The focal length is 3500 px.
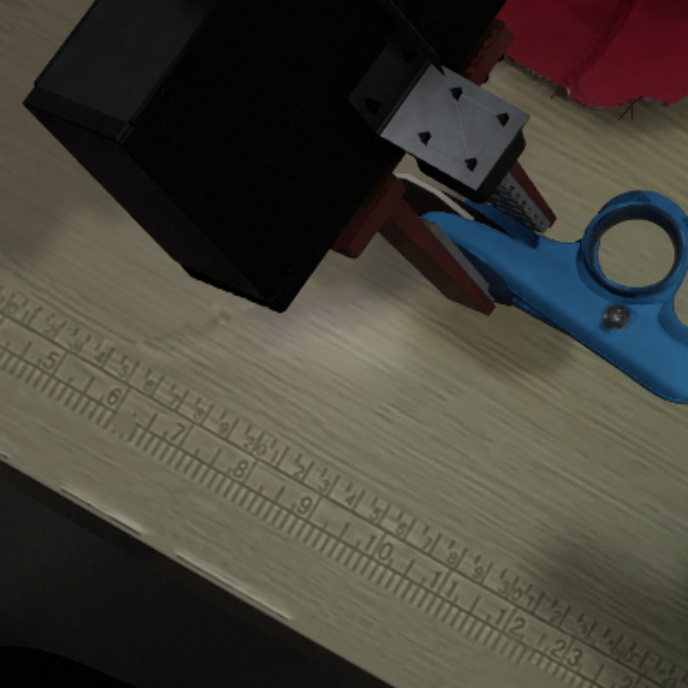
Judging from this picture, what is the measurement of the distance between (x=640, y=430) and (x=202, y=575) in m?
0.155

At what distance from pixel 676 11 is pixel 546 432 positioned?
0.150m

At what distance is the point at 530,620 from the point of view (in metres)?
1.158

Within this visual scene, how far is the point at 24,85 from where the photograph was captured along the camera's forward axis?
122.1 centimetres

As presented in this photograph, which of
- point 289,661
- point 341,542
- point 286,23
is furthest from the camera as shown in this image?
point 289,661

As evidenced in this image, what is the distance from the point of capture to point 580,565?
1163mm

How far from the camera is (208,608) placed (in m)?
1.958

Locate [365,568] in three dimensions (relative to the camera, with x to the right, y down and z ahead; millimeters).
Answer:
(7, 75, 1165)

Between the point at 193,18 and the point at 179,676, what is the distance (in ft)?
3.432

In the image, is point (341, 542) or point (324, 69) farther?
point (341, 542)

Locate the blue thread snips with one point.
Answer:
(499, 245)

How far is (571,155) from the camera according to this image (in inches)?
47.46

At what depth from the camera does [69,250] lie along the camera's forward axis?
3.946 feet

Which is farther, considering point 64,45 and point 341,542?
point 341,542

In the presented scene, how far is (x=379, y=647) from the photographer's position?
3.797 ft

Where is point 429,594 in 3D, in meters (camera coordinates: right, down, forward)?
(0.028, 0.083, 1.162)

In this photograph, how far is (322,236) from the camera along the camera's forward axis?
3.243 feet

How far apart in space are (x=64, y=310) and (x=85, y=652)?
2.561 ft
